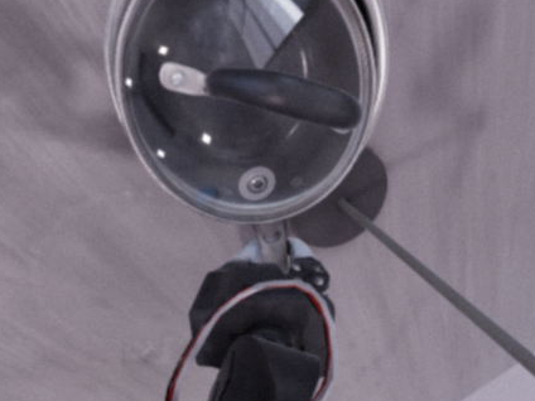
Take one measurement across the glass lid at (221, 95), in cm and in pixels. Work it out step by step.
Physical size ≈ 14.3 cm
Endpoints: (116, 95), (375, 95)
Size in pixels = 375 - 116 = 259 px
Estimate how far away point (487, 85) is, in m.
0.307
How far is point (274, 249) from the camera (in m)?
0.200
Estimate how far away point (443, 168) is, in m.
0.343
